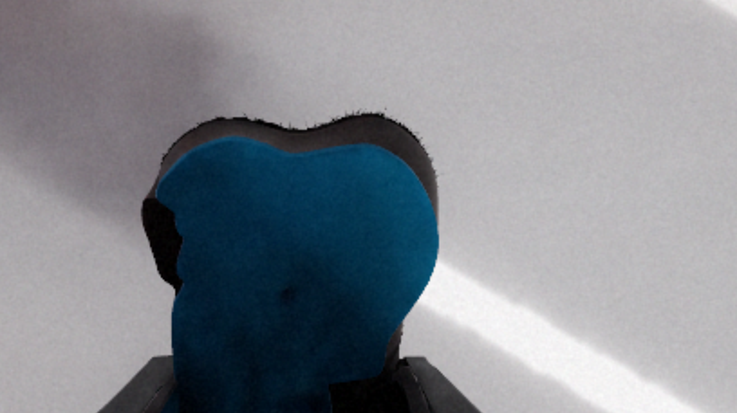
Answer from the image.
Which object has the greater depth, the surface at (432, 17) or the blue whiteboard eraser seen at (307, 336)? -> the surface at (432, 17)
What distance is the surface at (645, 222) from the camera at? -> ~21.5 cm
Distance from camera: which is greater, the surface at (400, 258) or the surface at (615, 321)? -> the surface at (615, 321)
How far is the surface at (248, 406) from me, looking through this camera? -> ~13.1 cm
